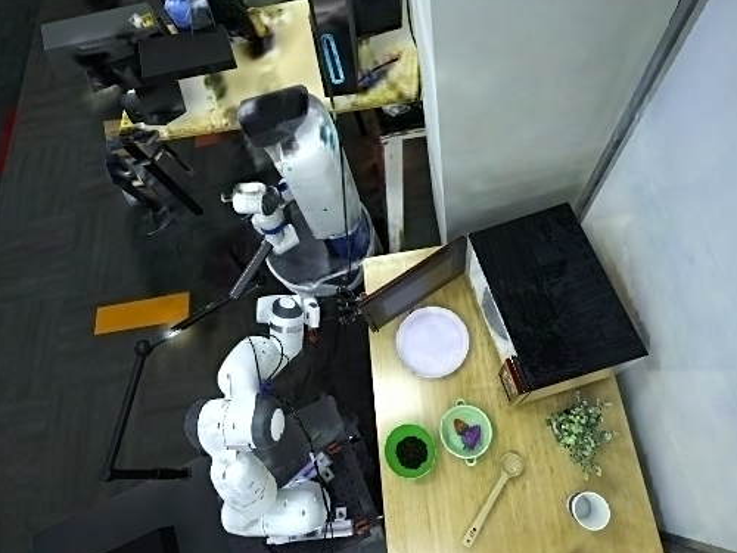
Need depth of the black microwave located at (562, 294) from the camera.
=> 4 feet
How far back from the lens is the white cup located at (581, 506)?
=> 5 feet
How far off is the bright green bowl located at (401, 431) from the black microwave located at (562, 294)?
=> 2 feet
